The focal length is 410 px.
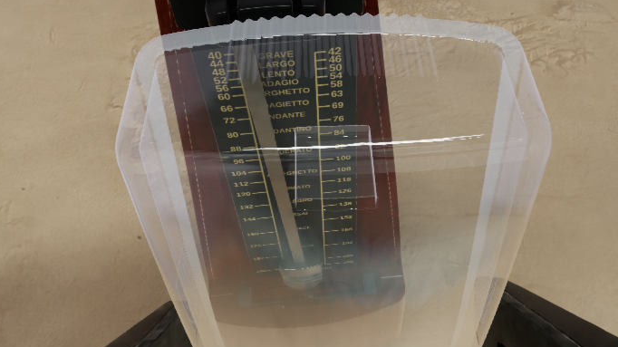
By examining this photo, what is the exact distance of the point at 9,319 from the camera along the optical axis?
9.36 inches

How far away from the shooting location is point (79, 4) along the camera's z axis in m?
0.35

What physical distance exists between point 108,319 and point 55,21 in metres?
0.25

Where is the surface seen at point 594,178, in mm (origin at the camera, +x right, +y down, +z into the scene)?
(189, 3, 259)

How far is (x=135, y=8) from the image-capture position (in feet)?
1.14

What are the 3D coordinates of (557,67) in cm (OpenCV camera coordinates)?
(19.4, -8.3, 30.3)

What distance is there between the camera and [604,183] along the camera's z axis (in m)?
0.26

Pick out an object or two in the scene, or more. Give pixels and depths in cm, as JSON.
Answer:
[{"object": "clear plastic metronome cover", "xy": [357, 282], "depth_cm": 4.6}]

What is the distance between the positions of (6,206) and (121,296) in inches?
3.93

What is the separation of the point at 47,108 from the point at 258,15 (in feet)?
0.97

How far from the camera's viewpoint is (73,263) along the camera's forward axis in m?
0.25

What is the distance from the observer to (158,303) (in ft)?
0.78

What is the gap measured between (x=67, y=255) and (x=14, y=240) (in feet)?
0.12

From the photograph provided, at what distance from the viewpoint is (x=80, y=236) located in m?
0.26

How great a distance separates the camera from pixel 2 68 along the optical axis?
322mm
